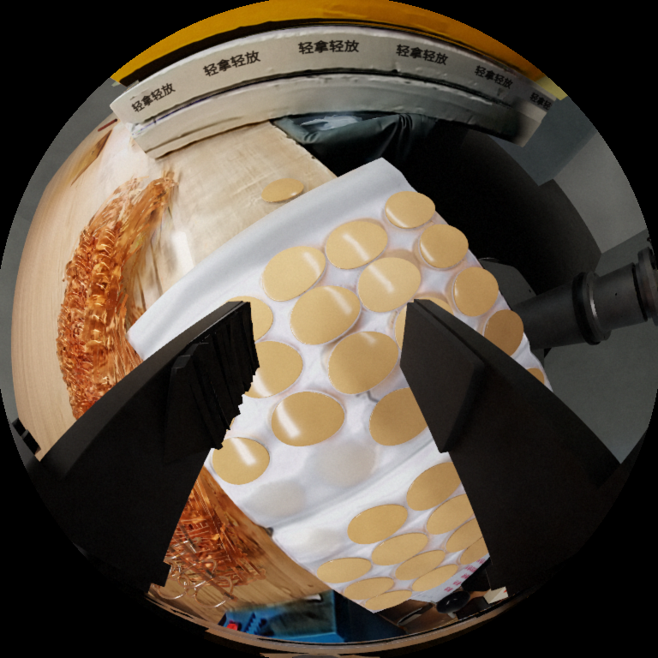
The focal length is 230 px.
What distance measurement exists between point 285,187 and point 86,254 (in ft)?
0.936

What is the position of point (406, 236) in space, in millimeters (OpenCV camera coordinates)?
(61, -73, 163)

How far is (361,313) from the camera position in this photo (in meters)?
0.155

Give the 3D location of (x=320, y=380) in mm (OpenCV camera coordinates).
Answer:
(-6, 34, 149)

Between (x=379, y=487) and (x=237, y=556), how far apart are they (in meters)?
0.154

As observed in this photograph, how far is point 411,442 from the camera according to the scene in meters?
0.141

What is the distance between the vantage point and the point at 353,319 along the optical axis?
0.151 m

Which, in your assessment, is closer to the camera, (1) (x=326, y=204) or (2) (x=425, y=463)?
(2) (x=425, y=463)

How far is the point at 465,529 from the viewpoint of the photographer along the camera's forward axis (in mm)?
119

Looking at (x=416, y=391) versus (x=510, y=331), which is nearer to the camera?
(x=416, y=391)

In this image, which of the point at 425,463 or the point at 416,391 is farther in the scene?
the point at 425,463

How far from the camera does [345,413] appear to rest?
0.476ft

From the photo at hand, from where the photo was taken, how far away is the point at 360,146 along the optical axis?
0.277 metres

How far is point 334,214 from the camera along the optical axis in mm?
166

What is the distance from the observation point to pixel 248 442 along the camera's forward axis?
0.459 feet

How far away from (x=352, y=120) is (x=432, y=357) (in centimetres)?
39.2

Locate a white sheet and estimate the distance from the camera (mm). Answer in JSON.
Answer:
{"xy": [311, 494], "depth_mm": 137}

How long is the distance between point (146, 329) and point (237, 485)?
5.64 inches

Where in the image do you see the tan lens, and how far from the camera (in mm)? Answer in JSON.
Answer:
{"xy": [388, 521], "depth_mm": 126}
